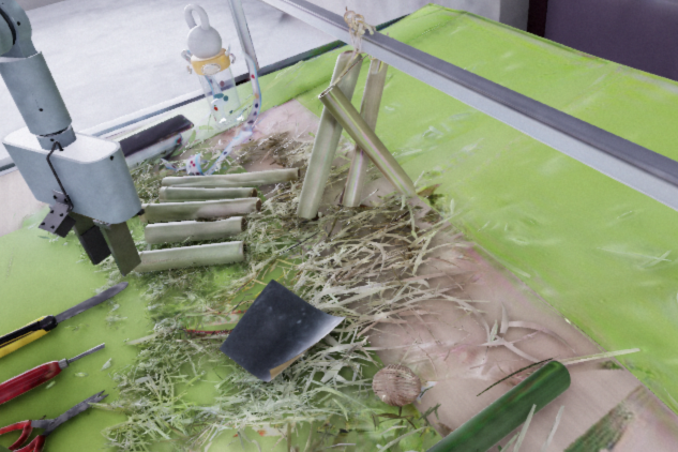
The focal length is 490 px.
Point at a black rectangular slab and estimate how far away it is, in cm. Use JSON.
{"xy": [165, 130], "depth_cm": 109.3}
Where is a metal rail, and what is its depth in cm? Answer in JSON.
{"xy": [668, 184], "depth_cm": 38.9}
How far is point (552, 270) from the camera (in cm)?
68.4
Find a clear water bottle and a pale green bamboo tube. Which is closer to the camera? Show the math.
Clear water bottle: at (215, 59), depth ~ 103.7 cm
Pale green bamboo tube: at (205, 232), depth ~ 81.3 cm
Compare the depths: 81.3 < 103.7
Answer: pale green bamboo tube
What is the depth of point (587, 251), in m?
0.70
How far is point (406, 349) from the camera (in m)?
0.62
